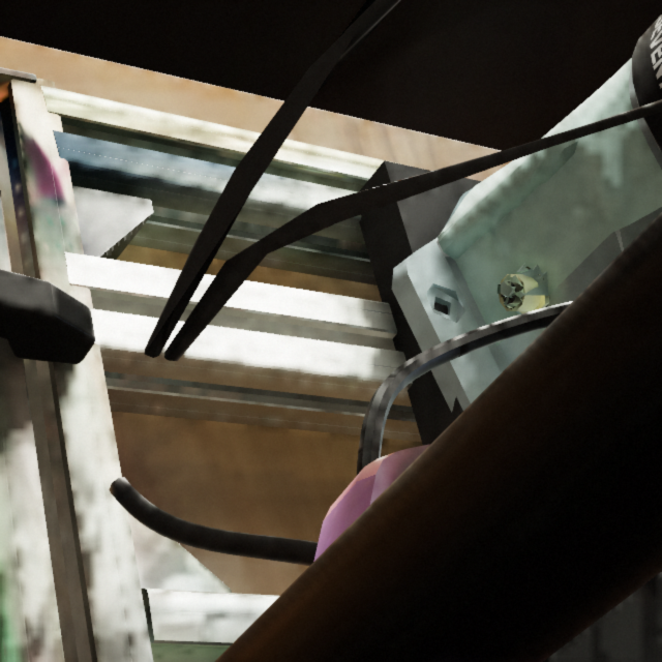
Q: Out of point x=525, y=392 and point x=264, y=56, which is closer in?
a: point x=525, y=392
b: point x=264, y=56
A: a: point x=525, y=392
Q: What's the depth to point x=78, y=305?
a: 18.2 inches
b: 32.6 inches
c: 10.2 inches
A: a: 18.2 inches
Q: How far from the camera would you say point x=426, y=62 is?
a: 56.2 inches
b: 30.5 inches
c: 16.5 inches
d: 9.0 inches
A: a: 56.2 inches
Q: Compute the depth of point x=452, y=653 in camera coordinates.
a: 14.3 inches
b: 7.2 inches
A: b: 7.2 inches
